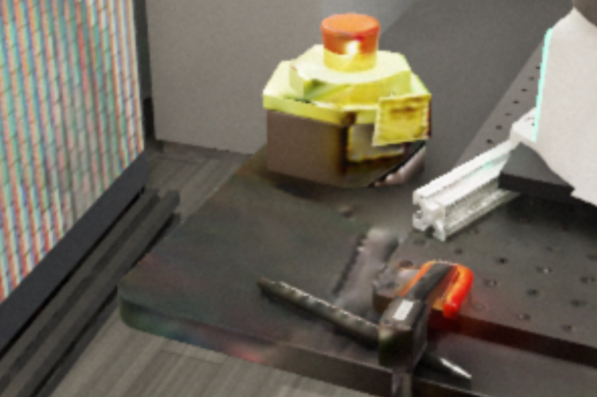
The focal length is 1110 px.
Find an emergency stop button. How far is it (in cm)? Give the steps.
Location: (343, 98)
Opposite edges: (347, 14), (347, 190)
Apparent size = 190 − 14 = 176 px
Actual size ≈ 12.2 cm
Depth = focal length × actual size ÷ apparent size = 1110 × 12.2 ÷ 176 = 76.9 cm
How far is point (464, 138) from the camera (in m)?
0.84
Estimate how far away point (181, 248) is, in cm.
70.4
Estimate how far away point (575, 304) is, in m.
0.62
